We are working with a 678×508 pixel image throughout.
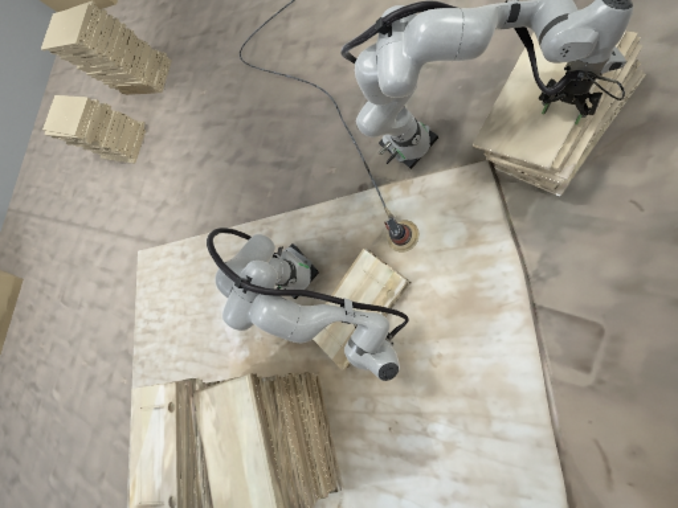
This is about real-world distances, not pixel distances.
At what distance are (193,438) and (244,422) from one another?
0.23 meters

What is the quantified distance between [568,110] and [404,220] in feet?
2.19

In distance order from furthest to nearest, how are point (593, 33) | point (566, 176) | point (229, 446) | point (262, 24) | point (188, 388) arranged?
point (262, 24), point (188, 388), point (229, 446), point (566, 176), point (593, 33)

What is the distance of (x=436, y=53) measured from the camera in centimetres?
88.2

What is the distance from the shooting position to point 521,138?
116.1cm

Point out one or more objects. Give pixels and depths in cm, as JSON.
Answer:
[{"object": "wooden board", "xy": [242, 471], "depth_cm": 117.6}]

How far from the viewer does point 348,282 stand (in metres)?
1.57

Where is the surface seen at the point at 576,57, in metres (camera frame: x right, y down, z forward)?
(0.570, -0.471, 0.888)

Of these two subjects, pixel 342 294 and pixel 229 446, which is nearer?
pixel 229 446

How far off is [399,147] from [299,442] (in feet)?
3.90

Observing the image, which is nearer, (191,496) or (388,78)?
(388,78)

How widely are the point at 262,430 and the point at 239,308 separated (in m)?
0.42

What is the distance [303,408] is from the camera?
1.42 metres

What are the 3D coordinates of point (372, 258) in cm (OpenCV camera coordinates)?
(14.0, 1.9, 153.6)

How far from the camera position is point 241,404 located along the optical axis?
4.029 feet

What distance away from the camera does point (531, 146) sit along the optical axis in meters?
1.14

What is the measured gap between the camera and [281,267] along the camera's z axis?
152.2 centimetres

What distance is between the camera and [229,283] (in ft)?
3.72
